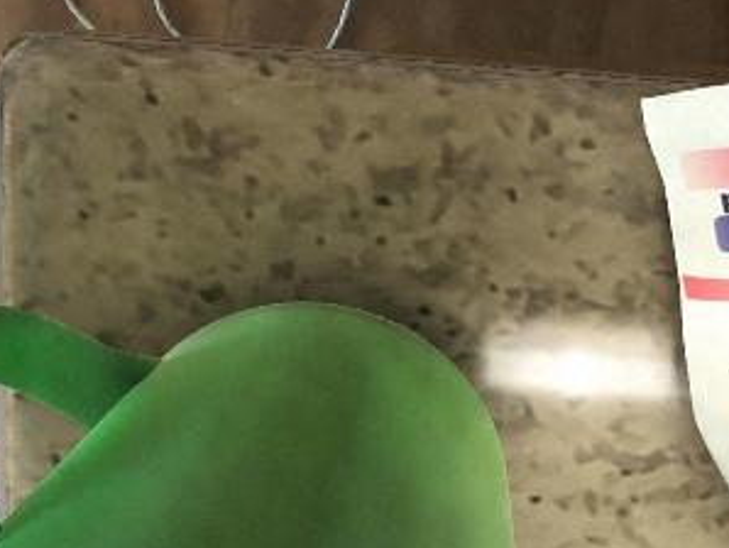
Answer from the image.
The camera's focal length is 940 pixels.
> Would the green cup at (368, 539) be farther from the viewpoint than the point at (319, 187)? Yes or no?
no
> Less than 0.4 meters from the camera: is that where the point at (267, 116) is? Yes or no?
yes
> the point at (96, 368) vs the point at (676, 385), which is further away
That's the point at (676, 385).
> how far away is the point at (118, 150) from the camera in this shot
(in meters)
It's about 0.182 meters away.
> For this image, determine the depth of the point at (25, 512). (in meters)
0.112 meters.
